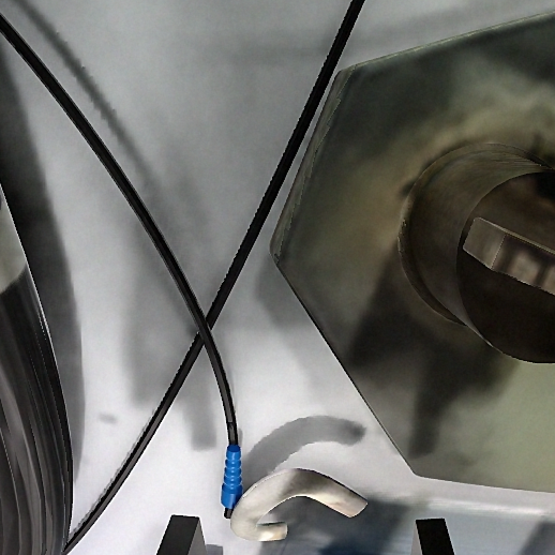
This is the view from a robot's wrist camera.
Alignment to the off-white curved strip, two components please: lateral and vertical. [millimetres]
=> left: 7, up: 6
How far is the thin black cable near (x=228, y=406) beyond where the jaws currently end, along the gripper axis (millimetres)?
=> 29
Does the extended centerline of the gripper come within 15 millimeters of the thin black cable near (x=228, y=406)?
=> Nope
